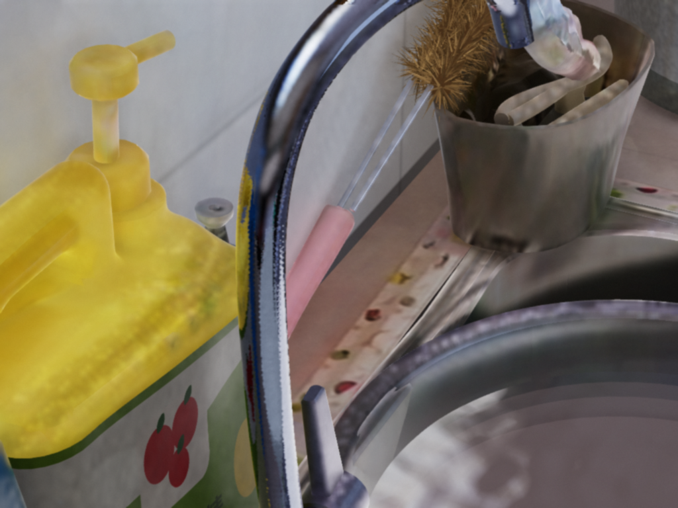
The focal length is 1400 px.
Can you tell how far the grey tap handle at <328, 491> is from the camera? Measure in millimeters.
around 603 millimetres

Pixel <230, 426> and the pink handled long brush at <461, 27>: which one is nearer to the camera?
pixel <230, 426>

Could you figure out which of pixel <158, 185> and pixel <345, 210> is farther away?
pixel <345, 210>

From where the camera stands, is pixel <253, 373> or pixel <484, 11> closer?
pixel <253, 373>

how far is it the pink handled long brush at <461, 27> to pixel <345, 210>
Measure in millimeters.
around 140 millimetres

What distance separates pixel <110, 153> from the camera? Measure in millimeters.
around 542 millimetres

From this vantage point, how far off is pixel <514, 55>? Measure in millimeters.
around 959 millimetres

need distance the grey tap handle at <328, 491> to pixel <230, 426>
Measure in millimeters.
around 60 millimetres

